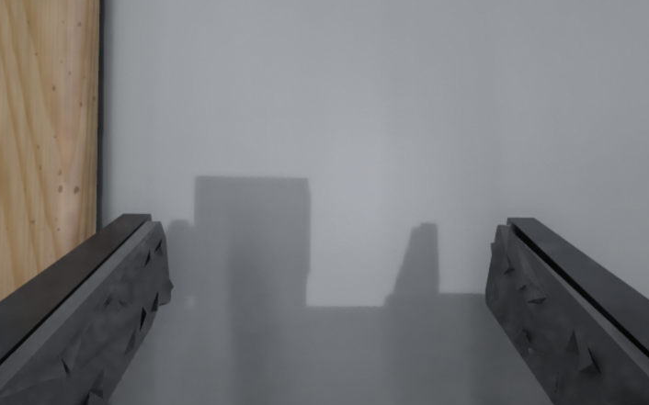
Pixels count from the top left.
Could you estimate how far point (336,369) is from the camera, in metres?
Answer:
0.110 metres
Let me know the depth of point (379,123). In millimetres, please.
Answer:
111 millimetres
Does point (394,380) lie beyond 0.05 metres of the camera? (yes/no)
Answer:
Yes
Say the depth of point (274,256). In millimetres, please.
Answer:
110 millimetres
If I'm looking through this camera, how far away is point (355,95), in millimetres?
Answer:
111 millimetres
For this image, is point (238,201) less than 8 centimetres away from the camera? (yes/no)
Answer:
No
